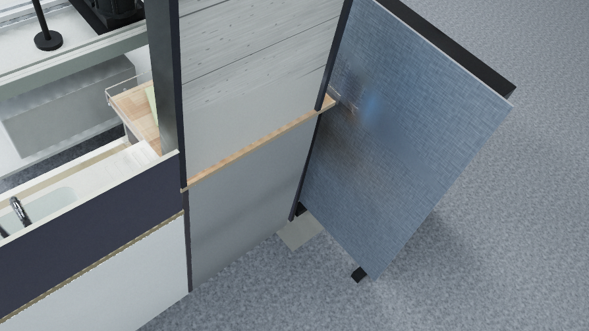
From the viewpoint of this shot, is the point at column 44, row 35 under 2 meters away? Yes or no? yes
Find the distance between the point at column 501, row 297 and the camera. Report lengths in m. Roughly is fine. 1.4
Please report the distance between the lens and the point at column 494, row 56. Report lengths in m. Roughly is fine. 2.0
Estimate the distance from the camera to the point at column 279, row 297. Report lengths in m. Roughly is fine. 1.2
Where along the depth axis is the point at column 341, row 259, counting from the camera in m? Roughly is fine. 1.3
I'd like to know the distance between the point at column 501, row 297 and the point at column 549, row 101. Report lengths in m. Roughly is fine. 1.0
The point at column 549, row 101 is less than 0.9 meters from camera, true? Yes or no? no
